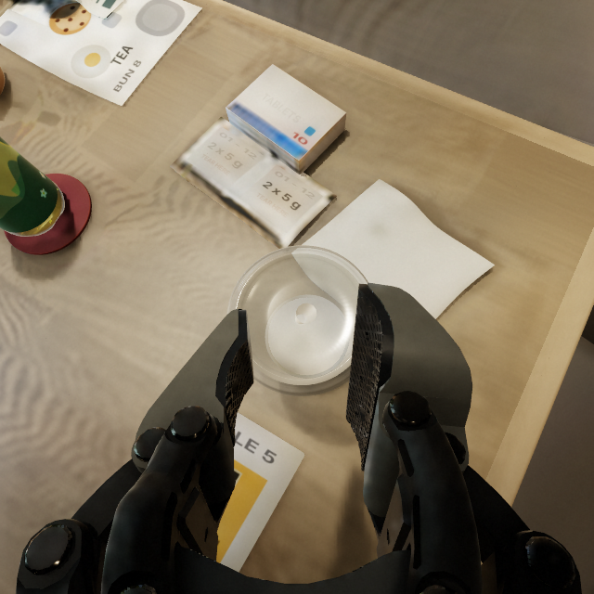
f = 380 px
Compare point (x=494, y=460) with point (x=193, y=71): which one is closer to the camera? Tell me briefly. Going with point (x=494, y=460).
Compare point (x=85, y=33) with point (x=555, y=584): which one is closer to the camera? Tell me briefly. Going with point (x=555, y=584).
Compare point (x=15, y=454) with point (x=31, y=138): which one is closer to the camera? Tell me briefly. Going with point (x=15, y=454).
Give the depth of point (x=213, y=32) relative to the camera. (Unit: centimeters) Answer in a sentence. The camera is 43.9 cm from point (x=213, y=32).
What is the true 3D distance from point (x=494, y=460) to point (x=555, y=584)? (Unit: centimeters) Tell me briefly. Around 26.9 cm, point to point.
